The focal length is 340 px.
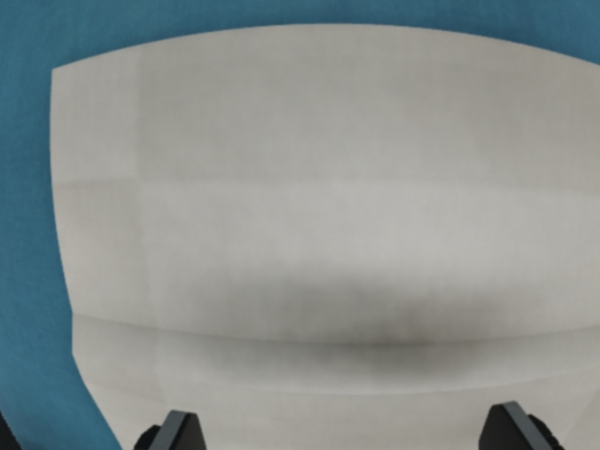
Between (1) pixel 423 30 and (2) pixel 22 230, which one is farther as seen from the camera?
(2) pixel 22 230

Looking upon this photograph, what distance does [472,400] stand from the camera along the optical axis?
4.22 inches

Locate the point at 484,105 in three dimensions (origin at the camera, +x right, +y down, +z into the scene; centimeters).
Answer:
(6.0, -3.9, 9.3)

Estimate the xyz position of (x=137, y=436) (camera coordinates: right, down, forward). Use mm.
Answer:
(-88, 112, 140)

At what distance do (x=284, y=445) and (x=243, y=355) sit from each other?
50 millimetres

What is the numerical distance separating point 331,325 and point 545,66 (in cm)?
12.1

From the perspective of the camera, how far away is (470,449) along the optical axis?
0.118 metres

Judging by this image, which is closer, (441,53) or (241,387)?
(441,53)

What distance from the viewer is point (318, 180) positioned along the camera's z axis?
0.105 metres

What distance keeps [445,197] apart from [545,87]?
0.184 ft

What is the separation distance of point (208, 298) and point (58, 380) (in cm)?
12.8

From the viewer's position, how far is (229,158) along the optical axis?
0.349ft

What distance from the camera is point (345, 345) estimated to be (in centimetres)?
11.5

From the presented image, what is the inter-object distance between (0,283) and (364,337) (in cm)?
19.7

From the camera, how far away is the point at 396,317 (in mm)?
111

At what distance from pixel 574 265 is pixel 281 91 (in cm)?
12.6

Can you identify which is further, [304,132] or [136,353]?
[136,353]

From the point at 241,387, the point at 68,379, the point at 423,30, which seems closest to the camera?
the point at 423,30

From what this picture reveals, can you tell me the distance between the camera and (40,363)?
14.6 cm

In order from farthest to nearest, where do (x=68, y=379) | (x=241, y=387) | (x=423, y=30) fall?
1. (x=68, y=379)
2. (x=241, y=387)
3. (x=423, y=30)

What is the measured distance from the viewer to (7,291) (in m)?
0.138

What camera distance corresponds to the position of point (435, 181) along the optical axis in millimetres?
100

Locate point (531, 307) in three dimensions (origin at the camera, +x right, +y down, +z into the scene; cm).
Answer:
(8.8, 3.2, 10.5)
